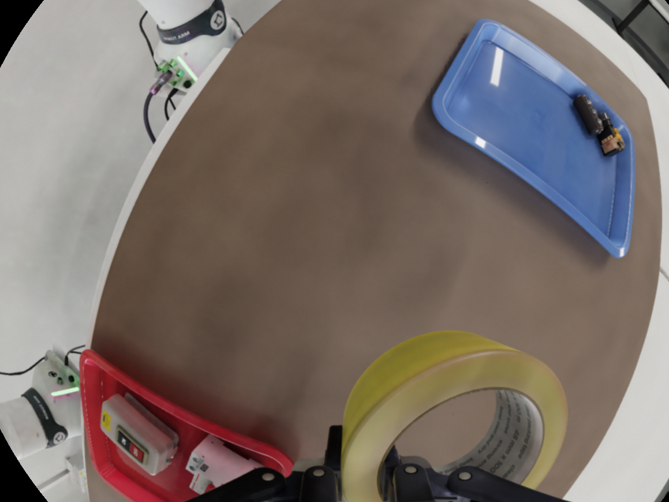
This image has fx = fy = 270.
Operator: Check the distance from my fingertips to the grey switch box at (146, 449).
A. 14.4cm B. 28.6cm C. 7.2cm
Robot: B. 28.6cm
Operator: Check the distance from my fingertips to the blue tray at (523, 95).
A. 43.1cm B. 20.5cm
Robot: A. 43.1cm
